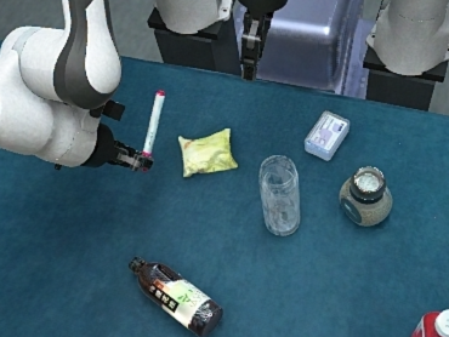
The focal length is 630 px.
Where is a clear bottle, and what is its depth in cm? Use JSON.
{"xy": [282, 177], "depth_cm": 110.4}
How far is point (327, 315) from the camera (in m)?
1.104
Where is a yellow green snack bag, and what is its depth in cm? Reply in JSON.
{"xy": [209, 159], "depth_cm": 124.7}
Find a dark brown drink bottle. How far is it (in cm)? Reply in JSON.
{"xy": [162, 292], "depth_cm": 108.6}
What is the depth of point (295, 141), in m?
1.272
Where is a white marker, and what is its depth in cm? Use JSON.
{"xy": [147, 144], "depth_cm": 110.2}
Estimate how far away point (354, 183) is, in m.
1.105
